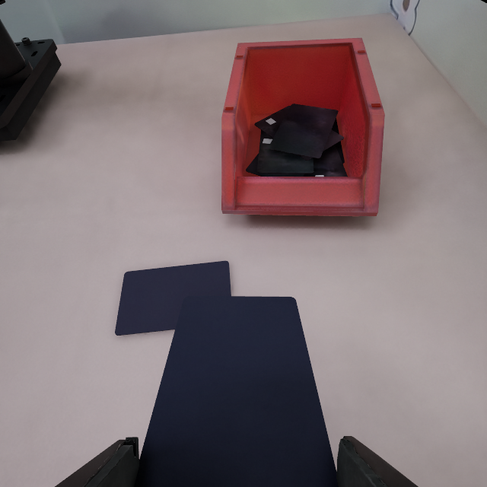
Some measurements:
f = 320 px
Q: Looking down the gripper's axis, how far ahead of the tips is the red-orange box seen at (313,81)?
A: approx. 30 centimetres
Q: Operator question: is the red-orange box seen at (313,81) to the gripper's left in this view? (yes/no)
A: no
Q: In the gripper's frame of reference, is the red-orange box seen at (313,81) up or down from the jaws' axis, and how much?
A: up: 18 centimetres
